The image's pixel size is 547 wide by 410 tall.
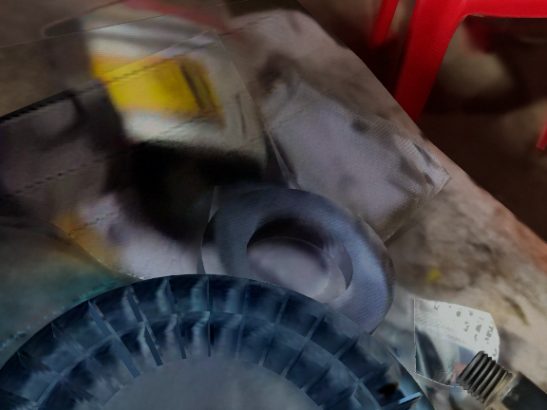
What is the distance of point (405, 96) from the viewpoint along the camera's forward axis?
1705mm

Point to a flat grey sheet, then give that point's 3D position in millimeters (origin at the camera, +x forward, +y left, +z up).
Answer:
(375, 155), at (418, -57, 28)

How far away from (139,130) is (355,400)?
203mm

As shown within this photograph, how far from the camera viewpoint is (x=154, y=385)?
8.01 inches

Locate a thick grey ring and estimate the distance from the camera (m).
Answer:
[346, 232], 0.368 m

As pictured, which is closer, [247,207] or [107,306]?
[107,306]

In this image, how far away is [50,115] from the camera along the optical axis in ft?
1.284

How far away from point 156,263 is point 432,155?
0.182m

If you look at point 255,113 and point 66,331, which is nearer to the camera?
point 66,331

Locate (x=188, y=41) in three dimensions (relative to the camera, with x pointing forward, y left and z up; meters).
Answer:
(0.476, 0.055, 0.106)

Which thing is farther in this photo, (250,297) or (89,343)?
(250,297)

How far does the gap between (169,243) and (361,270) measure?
93 mm

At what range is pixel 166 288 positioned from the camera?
0.234m

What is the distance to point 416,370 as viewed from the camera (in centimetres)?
33.6

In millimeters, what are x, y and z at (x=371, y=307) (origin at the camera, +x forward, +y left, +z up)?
(339, -45, -47)

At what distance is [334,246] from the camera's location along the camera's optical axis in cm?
36.8

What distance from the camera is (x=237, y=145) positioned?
0.404 m

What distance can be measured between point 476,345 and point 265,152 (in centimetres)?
15.2

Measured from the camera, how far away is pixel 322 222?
14.52 inches
